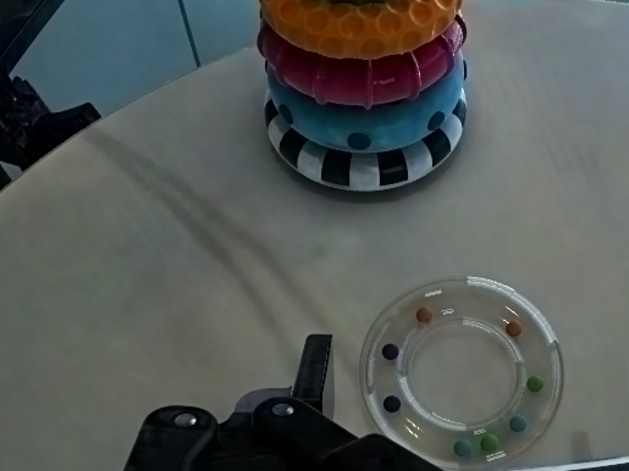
depth of the orange ring at pixel (432, 16):
21.0 centimeters
d_depth(the point at (119, 280), the clear ring at pixel (479, 448)):
7.4 centimeters
depth reading for the point at (38, 350):
25.7 centimeters
camera depth of the point at (536, 199):
27.8 centimeters
